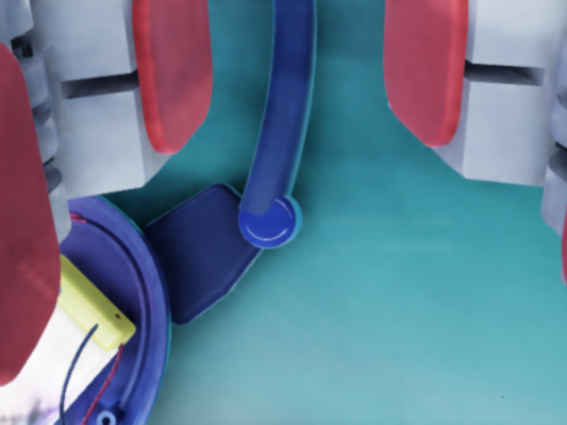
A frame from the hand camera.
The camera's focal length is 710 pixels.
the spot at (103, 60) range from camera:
10.2cm
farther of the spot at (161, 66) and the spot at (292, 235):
the spot at (292, 235)
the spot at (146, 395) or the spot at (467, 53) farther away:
the spot at (146, 395)
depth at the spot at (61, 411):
15.2cm
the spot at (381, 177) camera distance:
16.8cm
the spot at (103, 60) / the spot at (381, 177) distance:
8.3cm
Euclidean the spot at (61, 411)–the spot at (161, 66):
8.3cm
